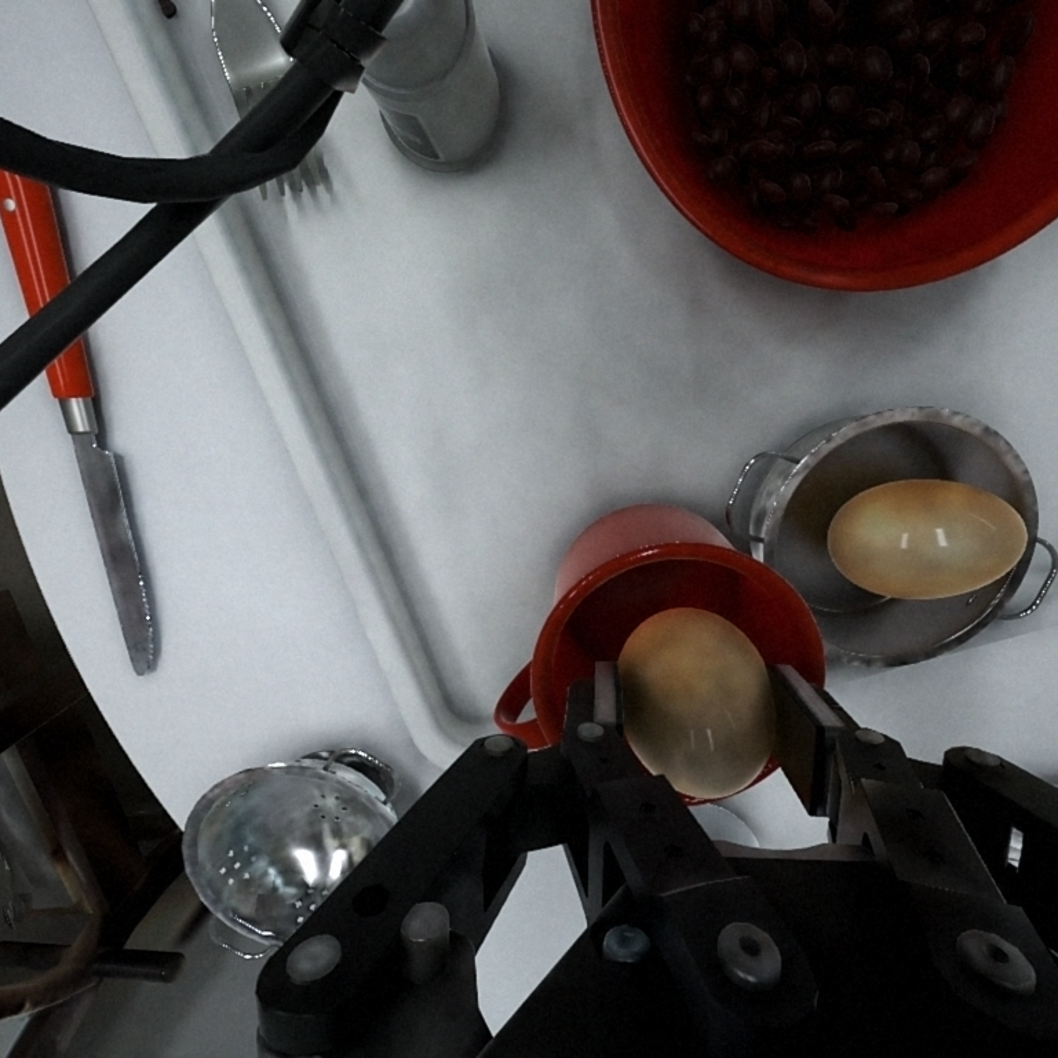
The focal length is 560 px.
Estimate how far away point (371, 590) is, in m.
0.22
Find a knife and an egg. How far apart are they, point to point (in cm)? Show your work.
Knife: at (113, 536), depth ~ 24.6 cm
Egg: at (695, 686), depth ~ 14.0 cm
Offset across the image ~ 23.4 cm
Depth offset = 24.6 - 14.0 = 10.6 cm
Straight-line distance = sqrt(offset across the image**2 + depth offset**2) = sqrt(23.4**2 + 10.6**2) = 25.7 cm
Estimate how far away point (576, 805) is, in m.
0.11
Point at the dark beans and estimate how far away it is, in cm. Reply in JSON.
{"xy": [821, 32], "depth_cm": 17.8}
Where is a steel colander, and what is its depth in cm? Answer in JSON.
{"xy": [261, 813], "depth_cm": 27.3}
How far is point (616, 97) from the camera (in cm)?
15.4
